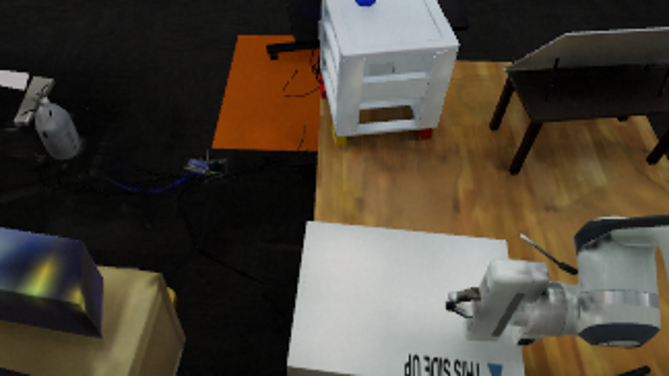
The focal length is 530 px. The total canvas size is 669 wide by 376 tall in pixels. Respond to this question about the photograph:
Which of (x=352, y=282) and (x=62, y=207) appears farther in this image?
(x=62, y=207)

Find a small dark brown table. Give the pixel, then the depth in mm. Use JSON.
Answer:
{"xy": [628, 81], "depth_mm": 1373}

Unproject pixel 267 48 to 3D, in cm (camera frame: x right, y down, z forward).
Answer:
(-36.1, -74.2, 283.7)

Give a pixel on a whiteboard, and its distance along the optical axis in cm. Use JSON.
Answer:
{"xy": [550, 54], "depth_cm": 123.5}

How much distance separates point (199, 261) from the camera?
2.03 metres

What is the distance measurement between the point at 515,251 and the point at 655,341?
0.32 m

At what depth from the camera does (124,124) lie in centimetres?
250.7

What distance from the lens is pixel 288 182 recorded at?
2.32 metres

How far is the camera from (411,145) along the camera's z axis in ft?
4.85

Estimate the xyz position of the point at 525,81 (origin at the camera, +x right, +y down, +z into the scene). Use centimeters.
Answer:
(46.0, -25.7, 136.0)

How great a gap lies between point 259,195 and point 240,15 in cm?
139.2

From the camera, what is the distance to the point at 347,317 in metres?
1.01

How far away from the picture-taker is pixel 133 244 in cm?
206.2

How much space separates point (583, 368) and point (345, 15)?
3.086 feet

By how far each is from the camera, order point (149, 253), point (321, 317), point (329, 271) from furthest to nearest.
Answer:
point (149, 253)
point (329, 271)
point (321, 317)

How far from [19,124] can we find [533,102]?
7.594 ft

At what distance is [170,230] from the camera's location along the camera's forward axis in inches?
83.38

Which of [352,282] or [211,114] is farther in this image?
[211,114]

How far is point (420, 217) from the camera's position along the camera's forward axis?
1.32 meters
